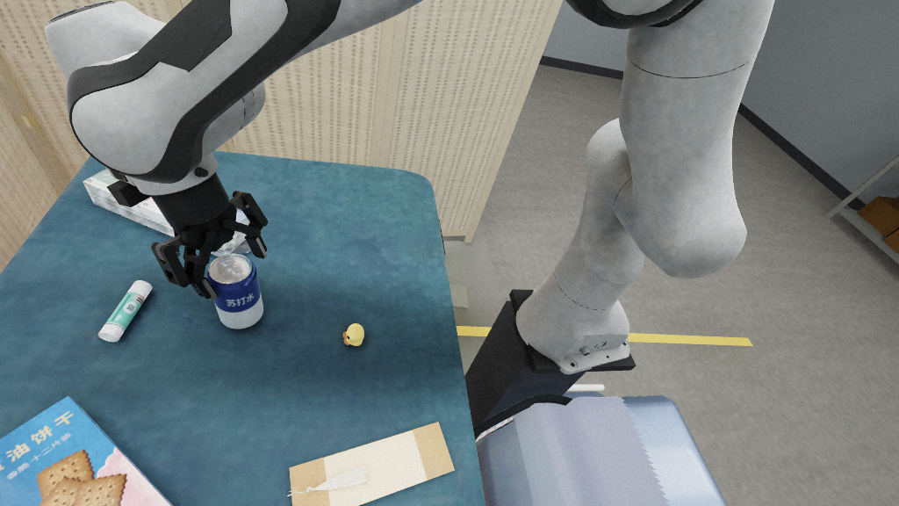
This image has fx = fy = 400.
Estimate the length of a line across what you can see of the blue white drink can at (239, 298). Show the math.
Physical size ~ 12.0 cm
Opposite edges: (225, 254), (248, 326)
Size in pixels = sqrt((248 - 225)**2 + (326 - 254)**2) = 76 px
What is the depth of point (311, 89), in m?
1.220
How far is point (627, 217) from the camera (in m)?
0.504
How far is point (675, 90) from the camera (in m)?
0.363
